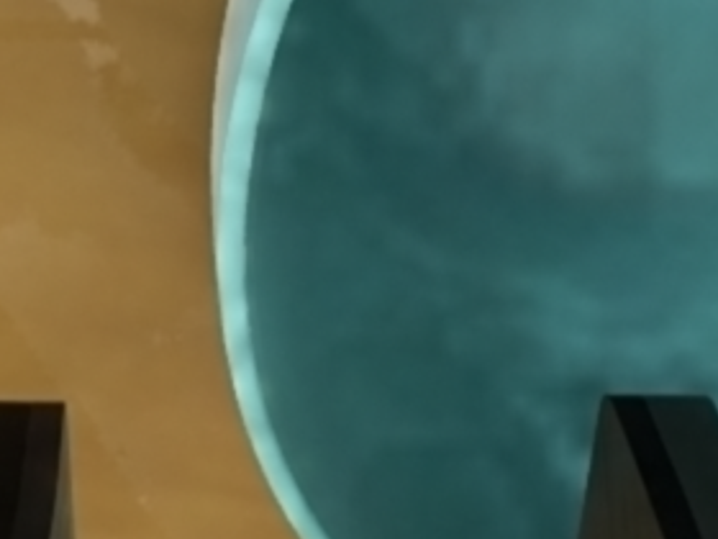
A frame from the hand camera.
The spot at (473, 129) is how far from the camera?
229 millimeters
If I'm looking through this camera, how far away is the spot at (232, 324)?
155 millimeters
Estimate depth: the spot at (470, 96).
226 millimeters
Give me the depth of the spot at (524, 491).
228 millimeters
What's the length of the vector from the spot at (470, 96) to the spot at (524, 491)?
59 millimeters
Which lies at a shorter distance from the camera: the spot at (175, 376) or the spot at (288, 288)?
the spot at (288, 288)
